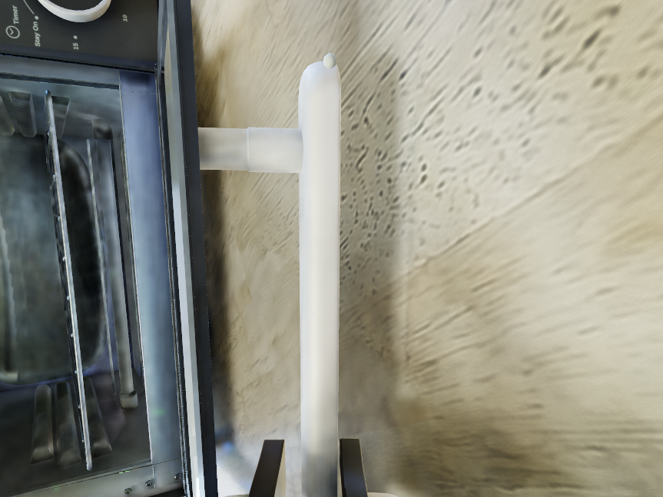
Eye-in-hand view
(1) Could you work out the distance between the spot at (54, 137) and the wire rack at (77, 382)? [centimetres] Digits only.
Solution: 17.1
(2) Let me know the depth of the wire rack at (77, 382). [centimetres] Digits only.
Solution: 29.4
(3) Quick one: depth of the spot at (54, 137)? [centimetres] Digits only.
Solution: 24.5
